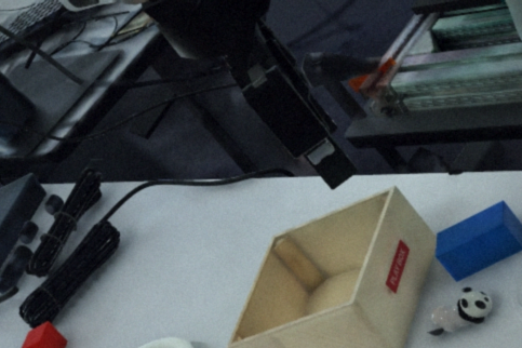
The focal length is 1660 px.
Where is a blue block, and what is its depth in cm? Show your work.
Location: (466, 250)
Edges: (440, 261), (520, 221)
Span in the image = sqrt((520 - 440)**2 + (261 - 221)**2) = 89 px
Actual span ~ 6.8 cm
Depth = focal length * actual span / span in the image = 1660 * 6.8 / 89 = 126.8 cm
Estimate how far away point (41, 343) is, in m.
1.61
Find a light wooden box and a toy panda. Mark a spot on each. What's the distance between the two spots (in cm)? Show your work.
Light wooden box: at (376, 244), depth ~ 126.6 cm
Toy panda: at (476, 302), depth ~ 120.4 cm
Difference across the image ~ 8.0 cm
Depth difference = 126.6 - 120.4 = 6.2 cm
Total distance = sqrt(difference across the image**2 + depth difference**2) = sqrt(8.0**2 + 6.2**2) = 10.1 cm
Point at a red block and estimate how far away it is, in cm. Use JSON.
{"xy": [35, 347], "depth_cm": 161.9}
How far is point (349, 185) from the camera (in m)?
1.50
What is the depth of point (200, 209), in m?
1.67
